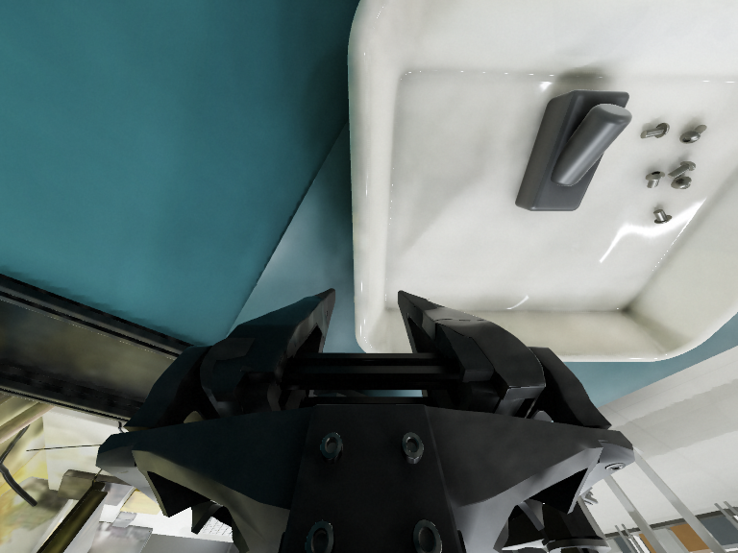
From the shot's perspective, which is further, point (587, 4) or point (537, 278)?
point (537, 278)

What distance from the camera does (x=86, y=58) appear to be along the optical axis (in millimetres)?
121

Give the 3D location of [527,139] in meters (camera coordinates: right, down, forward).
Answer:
(0.103, -0.089, 0.139)

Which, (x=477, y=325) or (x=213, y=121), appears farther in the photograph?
(x=213, y=121)

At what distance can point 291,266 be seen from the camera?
0.18 meters

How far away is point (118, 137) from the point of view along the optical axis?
0.14m

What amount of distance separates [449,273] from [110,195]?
26.9 centimetres

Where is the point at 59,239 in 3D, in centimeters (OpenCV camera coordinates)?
(-25.3, -3.0, 17.5)

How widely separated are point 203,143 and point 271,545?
0.643 ft

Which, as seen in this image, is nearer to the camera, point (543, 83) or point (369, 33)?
point (369, 33)

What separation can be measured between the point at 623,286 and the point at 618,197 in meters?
0.10

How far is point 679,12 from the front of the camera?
3.53 inches

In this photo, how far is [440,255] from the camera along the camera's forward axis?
0.18 meters

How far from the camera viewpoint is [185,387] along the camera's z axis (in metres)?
0.08

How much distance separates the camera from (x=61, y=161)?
14.7 cm

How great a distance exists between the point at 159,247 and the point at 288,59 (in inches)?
6.80

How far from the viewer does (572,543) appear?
0.36 meters
